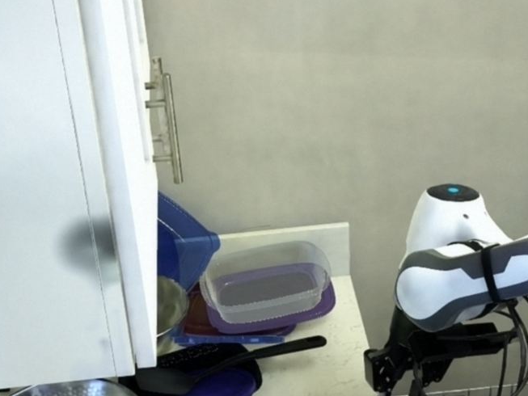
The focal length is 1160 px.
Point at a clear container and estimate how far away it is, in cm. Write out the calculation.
Location: (264, 297)
Endpoints: (203, 295), (330, 269)
Size in pixels = sqrt((330 - 203)^2 + (295 - 269)^2) = 130 px
Physical size: about 22.5 cm
Distance = focal length * physical size / size in pixels = 1160 * 22.5 / 130 = 200.8 cm
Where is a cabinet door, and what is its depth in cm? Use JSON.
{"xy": [135, 209], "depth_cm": 113.5}
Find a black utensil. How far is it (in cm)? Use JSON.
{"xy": [179, 385], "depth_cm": 184.5}
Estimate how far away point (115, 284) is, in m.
1.14
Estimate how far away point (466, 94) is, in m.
1.94
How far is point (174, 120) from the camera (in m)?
1.44
